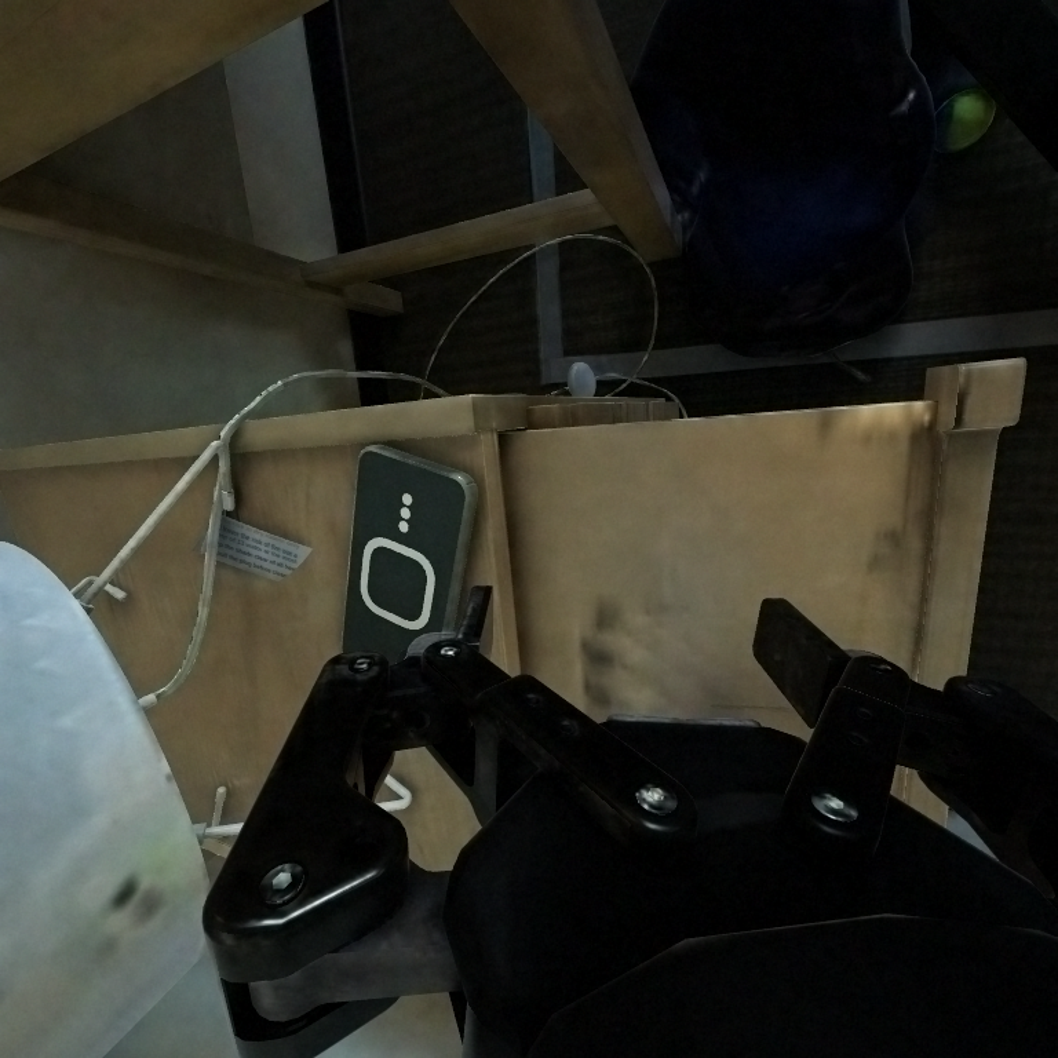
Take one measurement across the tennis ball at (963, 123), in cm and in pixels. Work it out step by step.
Physical span ≈ 6.4 cm
Endpoints: (943, 104), (978, 138)
Span in the image = √((978 - 943)² + (138 - 104)²) = 49 px
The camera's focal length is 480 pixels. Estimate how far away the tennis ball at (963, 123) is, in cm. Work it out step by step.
Depth = focal length · physical span / span in the image = 480 · 6.4 / 49 = 62.7 cm
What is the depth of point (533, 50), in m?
0.327
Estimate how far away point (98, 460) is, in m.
0.378
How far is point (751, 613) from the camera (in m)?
0.245
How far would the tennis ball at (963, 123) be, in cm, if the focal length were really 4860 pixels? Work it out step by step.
Depth = focal length · physical span / span in the image = 4860 · 6.4 / 49 = 634.8 cm
